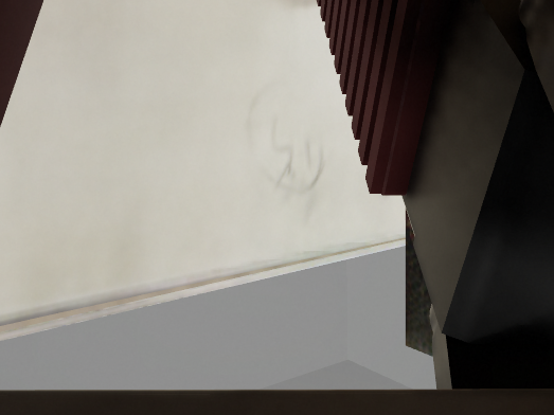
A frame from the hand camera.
### Find the depth of the point at (532, 407). (in mm)
The point at (532, 407) sits about 28 millimeters away.

### The point at (431, 404) further away than the point at (29, 12)? Reply YES or NO.
NO.

### Please report the distance between the lens and the point at (457, 11). (in mm)
It's 56 millimeters away.

### How far does the point at (343, 76) lie from the point of view of this shot in mm?
Roughly 82 millimeters.

### Need depth of the point at (381, 184) from the camera. (in mm)
I'd say 70 millimeters.

### What depth would a depth sensor at the camera report for the point at (376, 4) in mm?
Approximately 67 millimeters.

### Taking depth into account, what's the distance between the point at (532, 407) and the point at (343, 76) in mm?
approx 58 millimeters

